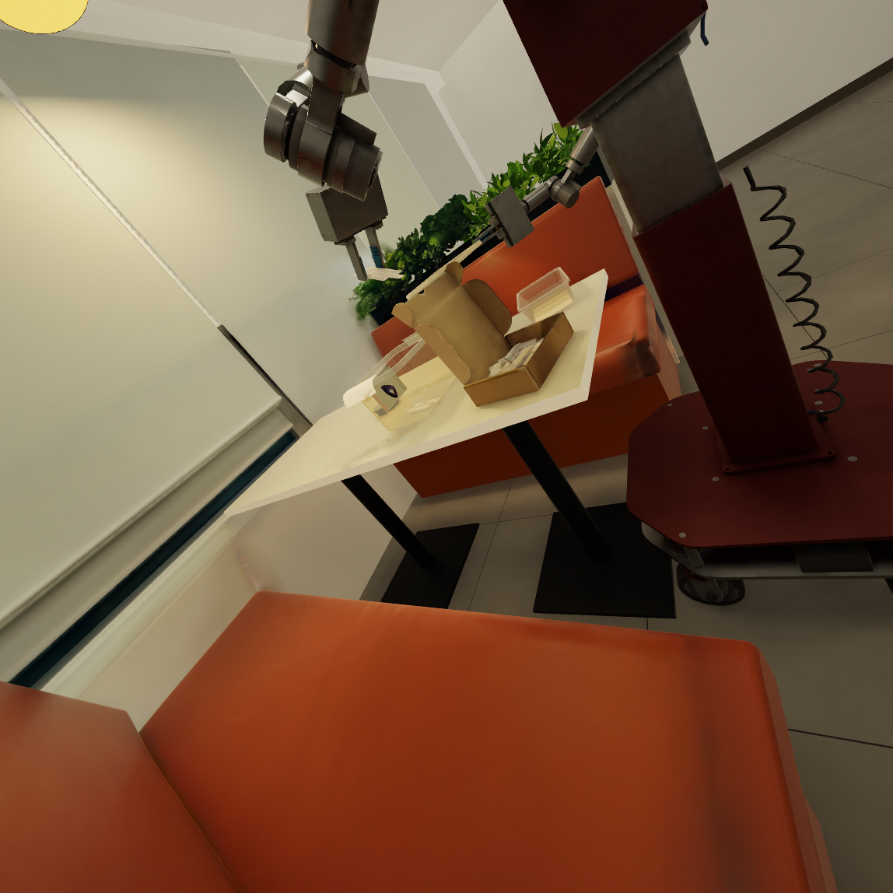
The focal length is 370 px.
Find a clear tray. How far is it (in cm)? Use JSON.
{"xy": [533, 297], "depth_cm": 105.6}
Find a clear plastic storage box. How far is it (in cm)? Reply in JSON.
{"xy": [404, 382], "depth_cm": 82.6}
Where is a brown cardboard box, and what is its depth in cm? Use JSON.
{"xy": [466, 334], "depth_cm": 76.5}
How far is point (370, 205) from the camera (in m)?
0.723
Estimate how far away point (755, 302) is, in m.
0.602
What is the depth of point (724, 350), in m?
0.660
